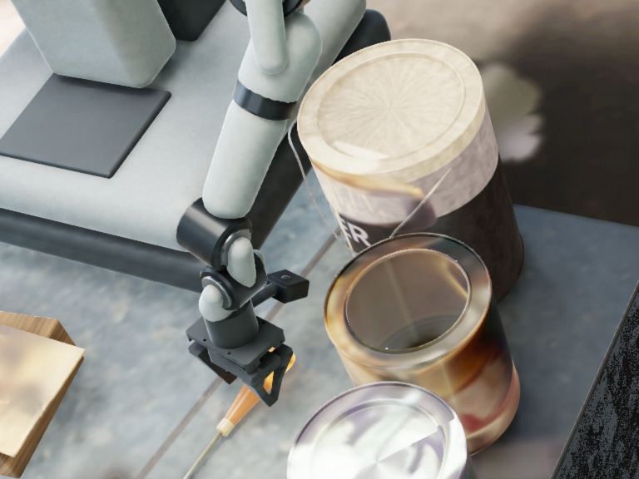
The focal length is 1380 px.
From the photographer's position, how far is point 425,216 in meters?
1.494

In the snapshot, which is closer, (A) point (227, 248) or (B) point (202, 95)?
(A) point (227, 248)

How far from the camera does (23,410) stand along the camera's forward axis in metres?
1.622

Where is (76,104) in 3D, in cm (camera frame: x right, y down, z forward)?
(-31.5, -17.5, 178.4)

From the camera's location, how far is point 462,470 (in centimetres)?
129.1

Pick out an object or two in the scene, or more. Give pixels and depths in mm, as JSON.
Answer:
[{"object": "paint bucket", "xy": [382, 175], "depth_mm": 1445}]

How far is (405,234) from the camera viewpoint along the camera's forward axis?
149.8cm

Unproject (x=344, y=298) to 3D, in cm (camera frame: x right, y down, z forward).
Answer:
(2.7, 6.2, 146.7)

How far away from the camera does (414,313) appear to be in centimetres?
159.4

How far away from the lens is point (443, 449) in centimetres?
131.3

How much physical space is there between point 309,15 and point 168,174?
0.298m

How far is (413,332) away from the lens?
1.615m

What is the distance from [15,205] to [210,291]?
42.5cm

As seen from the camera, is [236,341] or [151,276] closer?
[236,341]

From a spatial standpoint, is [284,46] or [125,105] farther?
[125,105]

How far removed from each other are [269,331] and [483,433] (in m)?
0.265

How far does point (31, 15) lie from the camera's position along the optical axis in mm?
1719

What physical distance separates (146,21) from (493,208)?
49.6 cm
